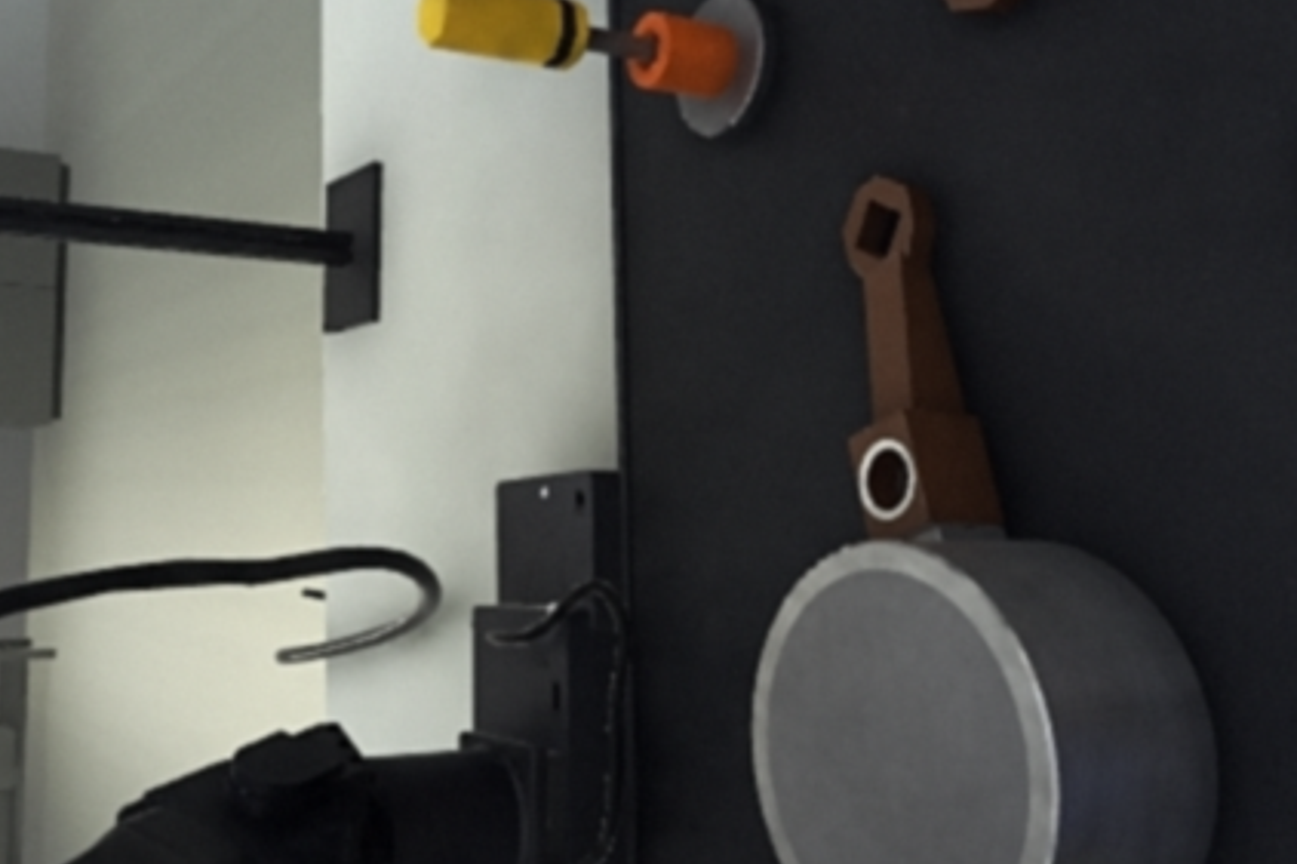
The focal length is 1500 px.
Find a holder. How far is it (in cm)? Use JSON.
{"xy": [717, 81], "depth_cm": 57.1}
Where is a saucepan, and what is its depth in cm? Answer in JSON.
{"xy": [1043, 837], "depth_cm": 36.1}
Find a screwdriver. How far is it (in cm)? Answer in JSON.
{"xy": [554, 19], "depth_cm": 53.4}
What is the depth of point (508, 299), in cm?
78.2
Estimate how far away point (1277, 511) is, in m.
0.377
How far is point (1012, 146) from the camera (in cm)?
45.9
